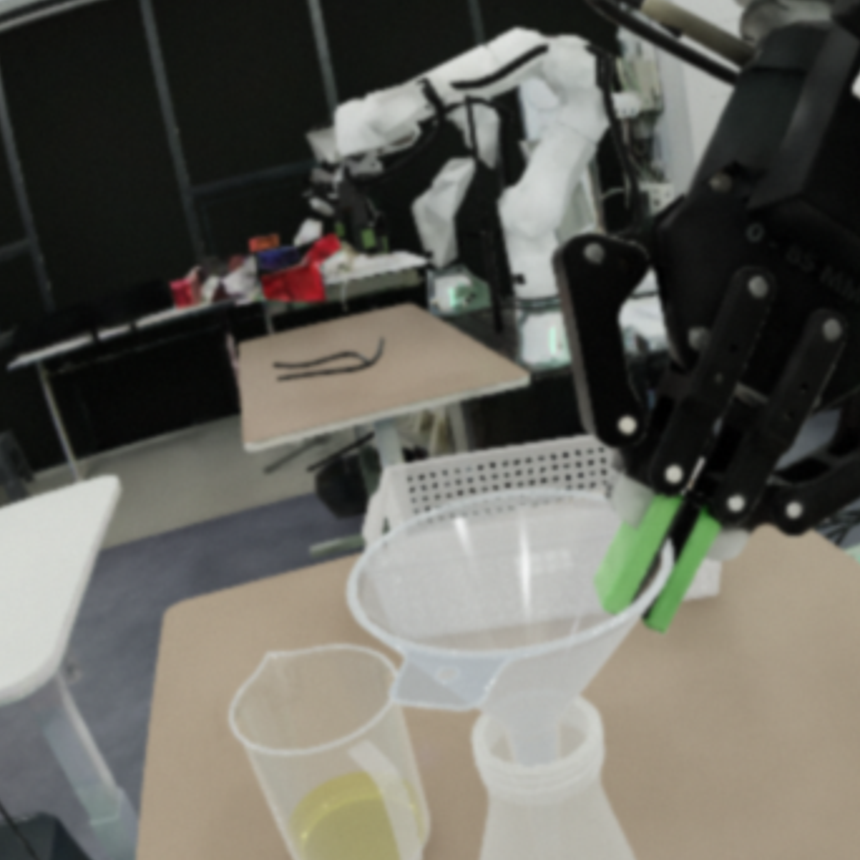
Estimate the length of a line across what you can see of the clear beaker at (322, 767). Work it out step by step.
True size ≈ 8.2 cm
Edges: (259, 782), (411, 748)
Size in the image = √((411 - 259)² + (782 - 748)²) = 156 px
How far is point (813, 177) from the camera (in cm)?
16.0
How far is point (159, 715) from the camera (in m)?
0.620
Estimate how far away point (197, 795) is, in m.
0.528
